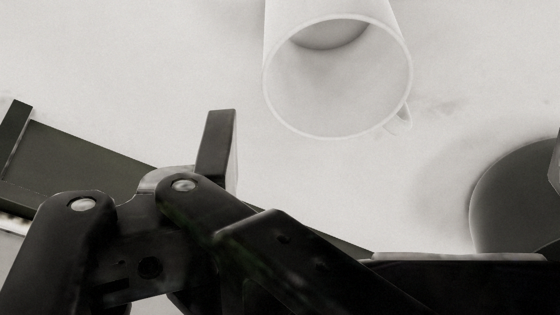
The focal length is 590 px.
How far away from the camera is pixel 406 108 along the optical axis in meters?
0.320

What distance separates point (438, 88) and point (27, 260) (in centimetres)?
31.7

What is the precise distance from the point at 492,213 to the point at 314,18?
21.0 centimetres

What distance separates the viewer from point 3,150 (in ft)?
1.110

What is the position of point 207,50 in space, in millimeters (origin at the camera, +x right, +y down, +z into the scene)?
(-43, -63, 349)

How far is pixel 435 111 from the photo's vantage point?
38.3 cm

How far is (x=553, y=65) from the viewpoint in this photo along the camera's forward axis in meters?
0.362

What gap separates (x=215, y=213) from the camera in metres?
0.105

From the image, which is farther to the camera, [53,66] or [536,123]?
[536,123]

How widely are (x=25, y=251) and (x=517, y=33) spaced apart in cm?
32.1

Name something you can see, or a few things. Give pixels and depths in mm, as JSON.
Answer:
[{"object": "white cup", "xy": [322, 44], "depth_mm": 343}]

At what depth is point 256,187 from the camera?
1.398ft

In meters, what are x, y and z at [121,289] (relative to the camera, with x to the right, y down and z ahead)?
(-0.030, 0.025, 0.113)

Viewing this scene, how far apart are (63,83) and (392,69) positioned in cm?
20.2

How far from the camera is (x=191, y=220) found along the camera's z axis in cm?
10.3

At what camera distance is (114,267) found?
111 millimetres

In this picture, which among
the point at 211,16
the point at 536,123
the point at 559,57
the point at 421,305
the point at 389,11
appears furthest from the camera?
the point at 536,123

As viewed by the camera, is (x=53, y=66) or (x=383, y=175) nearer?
(x=53, y=66)
